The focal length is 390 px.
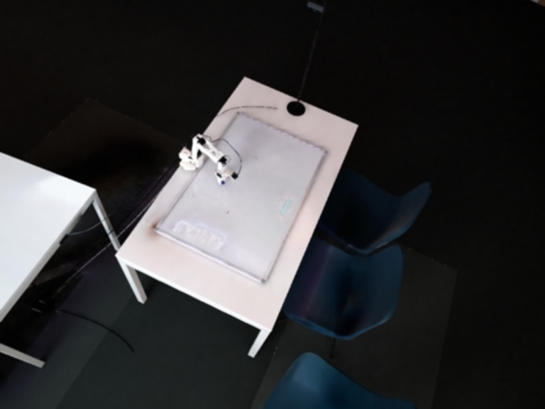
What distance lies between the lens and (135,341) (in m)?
2.291

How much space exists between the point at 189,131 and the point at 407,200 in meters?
1.787

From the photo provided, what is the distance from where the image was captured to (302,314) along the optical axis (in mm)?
2052

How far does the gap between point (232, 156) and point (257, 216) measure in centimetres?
39.6

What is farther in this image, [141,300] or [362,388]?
[141,300]

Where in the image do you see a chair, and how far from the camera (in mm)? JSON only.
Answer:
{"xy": [328, 294], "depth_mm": 2153}

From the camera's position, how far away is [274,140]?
225.6cm

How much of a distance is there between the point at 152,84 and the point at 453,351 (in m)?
3.103

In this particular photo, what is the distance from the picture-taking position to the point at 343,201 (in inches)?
97.48

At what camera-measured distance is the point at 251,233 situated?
75.99 inches

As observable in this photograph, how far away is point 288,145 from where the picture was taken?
2256mm

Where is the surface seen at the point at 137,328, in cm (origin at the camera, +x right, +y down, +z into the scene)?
(-81.4, 74.6, 232.8)

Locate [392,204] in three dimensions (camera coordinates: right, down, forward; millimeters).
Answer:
(770, 2, 2490)

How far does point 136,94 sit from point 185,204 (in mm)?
1740

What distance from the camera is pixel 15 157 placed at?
2.787 metres

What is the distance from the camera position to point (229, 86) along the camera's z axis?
136.62 inches

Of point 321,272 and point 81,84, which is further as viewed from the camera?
point 81,84
